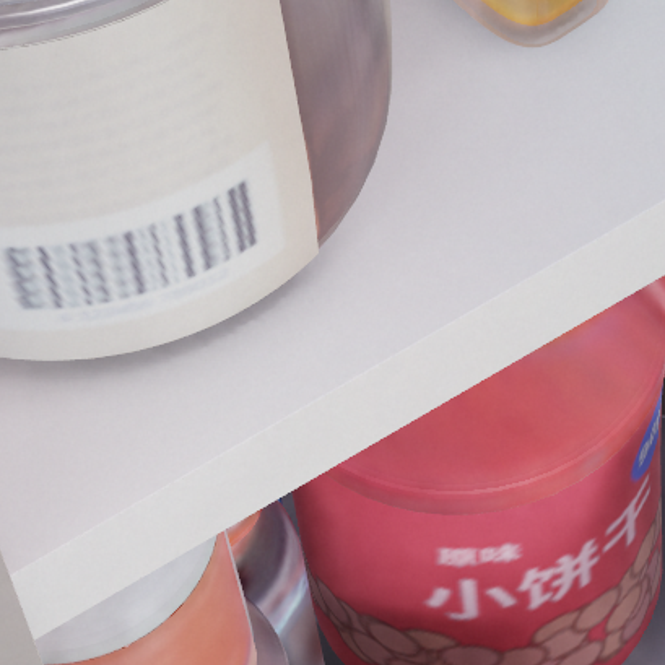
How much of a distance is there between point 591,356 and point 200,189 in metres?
0.32

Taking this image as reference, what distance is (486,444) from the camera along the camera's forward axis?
679 millimetres

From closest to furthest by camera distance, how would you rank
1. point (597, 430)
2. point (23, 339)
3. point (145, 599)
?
point (23, 339)
point (145, 599)
point (597, 430)

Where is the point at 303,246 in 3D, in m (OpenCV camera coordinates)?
(-0.004, -0.011, 0.401)

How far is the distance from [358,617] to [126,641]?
188mm

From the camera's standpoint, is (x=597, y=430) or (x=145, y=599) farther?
(x=597, y=430)

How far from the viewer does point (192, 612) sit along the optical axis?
1.891 feet

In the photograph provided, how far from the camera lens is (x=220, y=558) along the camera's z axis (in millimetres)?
583

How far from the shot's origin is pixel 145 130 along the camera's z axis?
0.36m

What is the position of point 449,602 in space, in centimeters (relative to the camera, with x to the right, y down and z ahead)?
(2.7, 6.3, 72.1)

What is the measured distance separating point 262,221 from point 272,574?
326 millimetres

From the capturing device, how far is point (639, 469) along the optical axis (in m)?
0.71

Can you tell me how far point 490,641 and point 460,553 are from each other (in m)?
0.04

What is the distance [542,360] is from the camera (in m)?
0.69

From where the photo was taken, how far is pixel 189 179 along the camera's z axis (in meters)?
0.38

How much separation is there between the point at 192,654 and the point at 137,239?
218 mm

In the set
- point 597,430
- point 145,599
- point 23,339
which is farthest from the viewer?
point 597,430

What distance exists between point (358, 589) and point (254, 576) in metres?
0.04

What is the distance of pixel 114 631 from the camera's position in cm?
56.3

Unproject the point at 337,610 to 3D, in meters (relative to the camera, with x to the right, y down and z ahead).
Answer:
(0.001, 0.068, 0.759)

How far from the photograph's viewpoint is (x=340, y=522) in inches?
27.98
